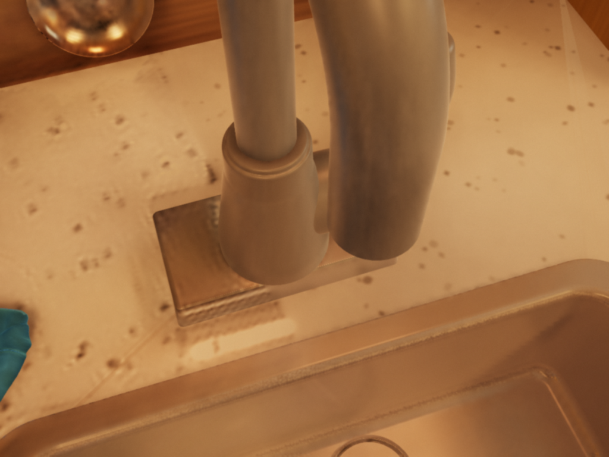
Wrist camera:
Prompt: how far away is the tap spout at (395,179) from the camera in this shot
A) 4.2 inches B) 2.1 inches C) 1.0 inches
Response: A)

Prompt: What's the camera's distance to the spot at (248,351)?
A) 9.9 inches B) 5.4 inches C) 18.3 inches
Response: A)

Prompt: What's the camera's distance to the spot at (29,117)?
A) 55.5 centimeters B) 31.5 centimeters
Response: B)

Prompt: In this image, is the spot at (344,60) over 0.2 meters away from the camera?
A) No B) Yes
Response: A)

